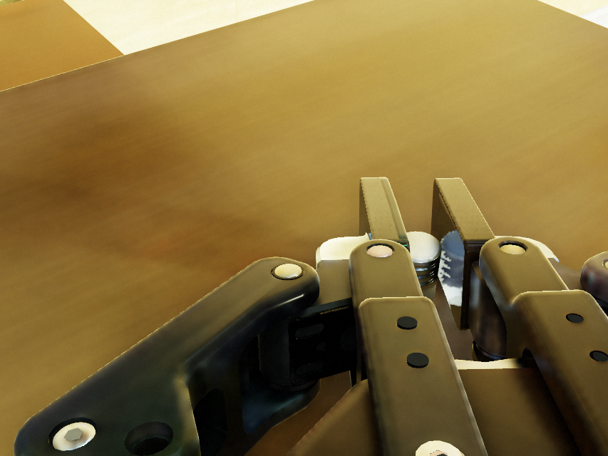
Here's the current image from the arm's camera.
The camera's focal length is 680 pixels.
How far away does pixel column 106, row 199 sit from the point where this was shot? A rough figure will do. Close to 20 cm.
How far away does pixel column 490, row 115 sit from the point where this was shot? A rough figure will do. Close to 23 cm.
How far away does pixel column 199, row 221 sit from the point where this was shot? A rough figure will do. Close to 19 cm.
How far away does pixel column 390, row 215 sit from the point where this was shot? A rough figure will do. Close to 15 cm.
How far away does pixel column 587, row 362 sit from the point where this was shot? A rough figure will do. Close to 9 cm.
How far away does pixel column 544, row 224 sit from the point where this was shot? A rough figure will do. Close to 19 cm.
